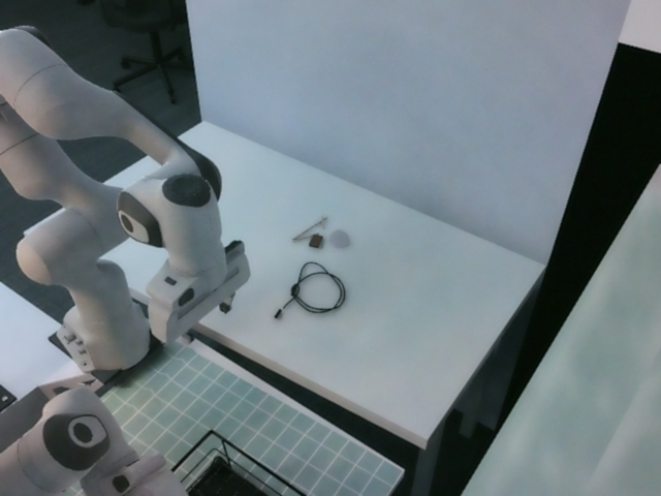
Query: The surface at (412, 96) vs the black dish rack located at (222, 470): how much deeper into the scene is the first? Give it in m.
Result: The surface at (412, 96) is 0.42 m farther back.
Query: Could you check if the cable located at (296, 285) is closer to the camera than 4 m?
Result: Yes.
Query: Between the surface at (321, 76) and the surface at (52, 254), which is at greater depth?
Result: The surface at (321, 76) sits farther back.
Query: Is the distance from the camera to the surface at (445, 376) smaller than the distance from the camera to the surface at (83, 238)?
Result: No.
Query: Estimate the distance between the camera and the surface at (367, 51). Give it in m.
Result: I'd say 1.69 m.
Query: How far back from the lens is the surface at (294, 109)? Give it in m.
Result: It's about 1.96 m away.
